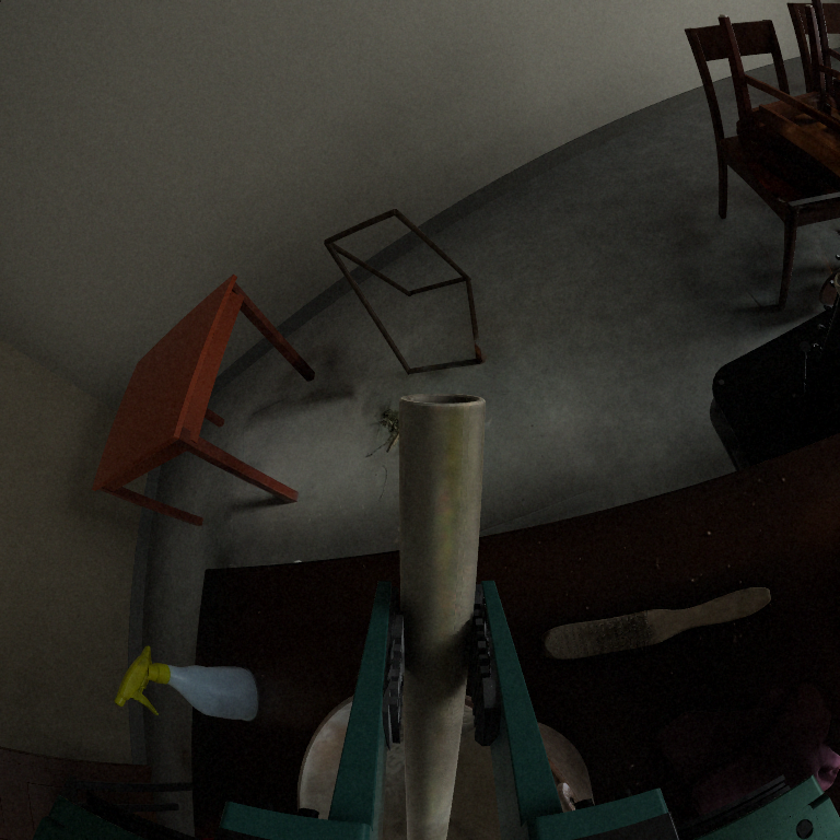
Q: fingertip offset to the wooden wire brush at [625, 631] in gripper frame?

180 millimeters right / 186 millimeters down / 130 millimeters forward

